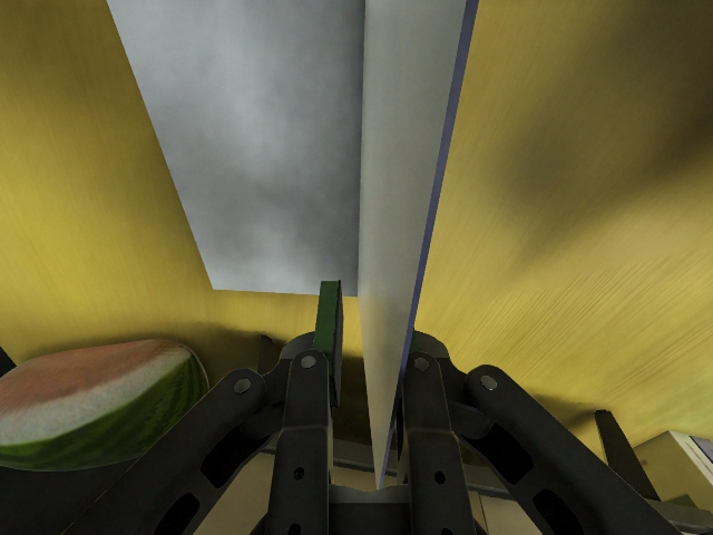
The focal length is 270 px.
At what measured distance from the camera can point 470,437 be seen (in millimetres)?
86

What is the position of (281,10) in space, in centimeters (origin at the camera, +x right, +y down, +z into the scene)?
(-4.1, -14.1, 14.9)

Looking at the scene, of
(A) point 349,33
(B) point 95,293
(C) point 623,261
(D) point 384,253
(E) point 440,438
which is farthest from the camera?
(B) point 95,293

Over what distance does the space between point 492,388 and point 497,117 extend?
200 millimetres

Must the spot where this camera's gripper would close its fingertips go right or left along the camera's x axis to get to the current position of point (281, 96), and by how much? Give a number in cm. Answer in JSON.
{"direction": "left", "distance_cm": 5.0}

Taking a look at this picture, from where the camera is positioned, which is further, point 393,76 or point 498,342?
point 498,342

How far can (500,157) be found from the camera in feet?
0.70

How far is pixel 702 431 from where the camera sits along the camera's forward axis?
415 mm

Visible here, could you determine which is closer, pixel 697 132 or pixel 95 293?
pixel 697 132

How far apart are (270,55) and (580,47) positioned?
7.72 inches

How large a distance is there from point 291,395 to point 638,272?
1.150 feet

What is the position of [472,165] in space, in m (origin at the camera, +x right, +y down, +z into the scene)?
(0.094, -0.082, 0.219)

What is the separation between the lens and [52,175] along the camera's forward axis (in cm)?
24.9

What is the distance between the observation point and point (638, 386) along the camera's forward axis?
1.193 feet

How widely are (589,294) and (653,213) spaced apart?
92 millimetres

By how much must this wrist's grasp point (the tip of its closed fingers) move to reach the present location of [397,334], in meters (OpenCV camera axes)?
(0.009, 0.005, -0.047)

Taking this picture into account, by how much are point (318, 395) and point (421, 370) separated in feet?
0.10

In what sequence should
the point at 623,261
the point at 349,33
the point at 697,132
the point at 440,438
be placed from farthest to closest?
the point at 623,261 → the point at 697,132 → the point at 349,33 → the point at 440,438

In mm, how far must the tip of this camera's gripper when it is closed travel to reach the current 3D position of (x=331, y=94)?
132

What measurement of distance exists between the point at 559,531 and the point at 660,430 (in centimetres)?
58.0

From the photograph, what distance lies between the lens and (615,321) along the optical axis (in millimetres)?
302

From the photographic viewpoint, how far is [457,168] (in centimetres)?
22.2

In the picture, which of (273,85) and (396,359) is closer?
(396,359)

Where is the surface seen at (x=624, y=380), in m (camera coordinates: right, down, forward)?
(0.354, 0.149, 0.359)

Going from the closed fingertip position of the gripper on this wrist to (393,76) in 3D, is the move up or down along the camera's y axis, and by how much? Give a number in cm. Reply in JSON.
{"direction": "up", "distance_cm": 6.9}

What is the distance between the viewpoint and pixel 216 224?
0.23 metres

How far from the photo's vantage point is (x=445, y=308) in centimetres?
30.8
